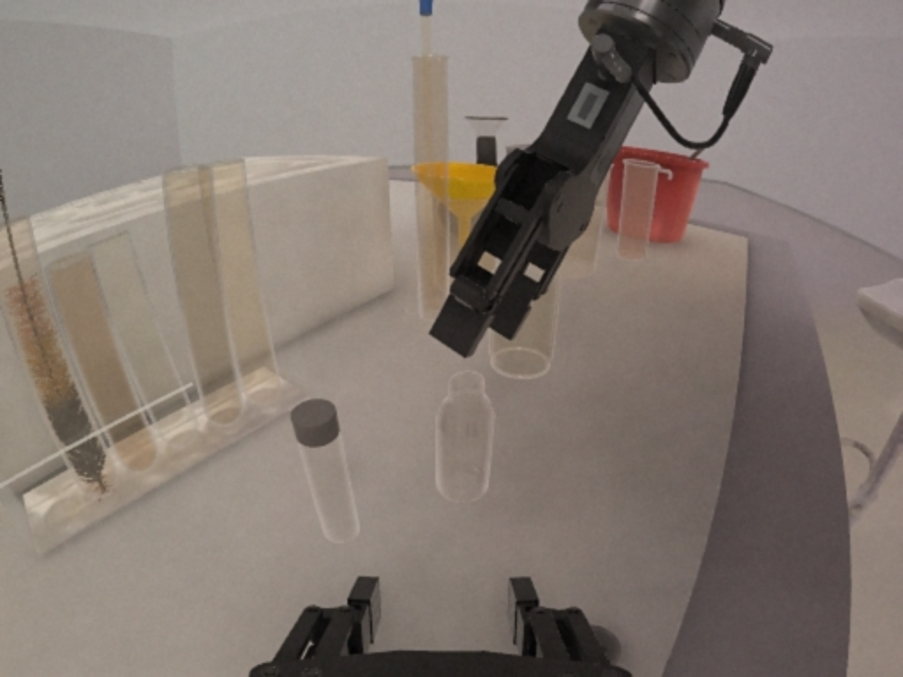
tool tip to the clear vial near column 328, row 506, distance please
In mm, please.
81 millimeters
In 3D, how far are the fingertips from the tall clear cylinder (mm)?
329 millimeters
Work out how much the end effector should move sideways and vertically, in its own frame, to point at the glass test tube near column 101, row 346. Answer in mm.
192 millimeters to the left / 96 millimeters up
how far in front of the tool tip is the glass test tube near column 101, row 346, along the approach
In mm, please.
50 millimeters
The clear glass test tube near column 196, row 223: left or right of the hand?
left
